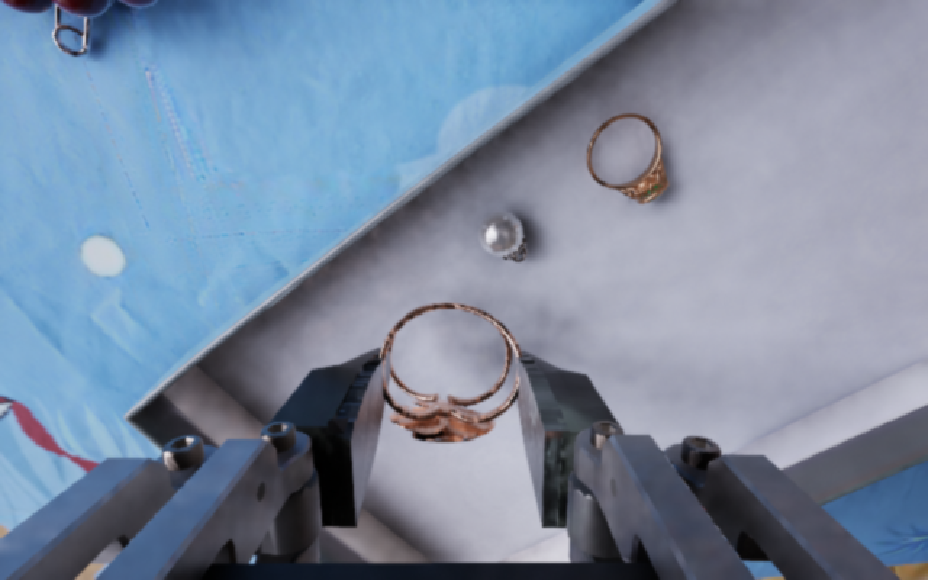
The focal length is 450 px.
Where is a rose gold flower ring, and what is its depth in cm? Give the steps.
Location: (454, 427)
Endpoints: (450, 301), (450, 442)
Span in pixels = 442 - 301 = 141 px
Actual span ~ 3.9 cm
Distance from the camera = focal length * actual span / span in pixels = 450 * 3.9 / 141 = 12.4 cm
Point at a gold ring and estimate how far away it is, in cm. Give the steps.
Location: (651, 183)
Endpoints: (617, 116), (632, 199)
Span in pixels = sqrt((632 - 617)**2 + (199 - 116)**2) = 84 px
Actual span ~ 2.5 cm
Distance from the camera = focal length * actual span / span in pixels = 450 * 2.5 / 84 = 13.4 cm
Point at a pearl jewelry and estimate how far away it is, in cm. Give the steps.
Location: (509, 234)
Endpoints: (478, 237), (524, 237)
Span in pixels = 524 - 478 = 46 px
Actual span ~ 1.4 cm
Distance from the camera = focal length * actual span / span in pixels = 450 * 1.4 / 46 = 13.7 cm
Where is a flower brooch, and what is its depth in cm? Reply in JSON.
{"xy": [86, 44], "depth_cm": 11.6}
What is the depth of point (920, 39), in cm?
12.5
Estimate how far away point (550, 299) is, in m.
0.156
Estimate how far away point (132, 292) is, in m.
0.151
